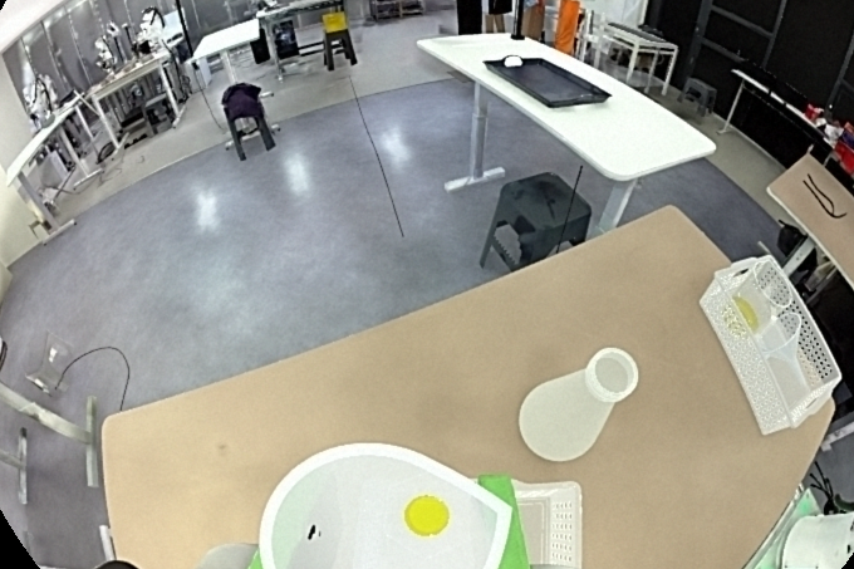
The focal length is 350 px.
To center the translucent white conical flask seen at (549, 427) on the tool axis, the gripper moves 12.1 cm to the right and 14.4 cm down.
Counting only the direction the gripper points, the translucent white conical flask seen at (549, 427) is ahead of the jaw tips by 22.9 cm.
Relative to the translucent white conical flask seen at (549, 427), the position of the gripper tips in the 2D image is lower.
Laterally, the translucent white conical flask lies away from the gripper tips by 12.1 cm to the right.
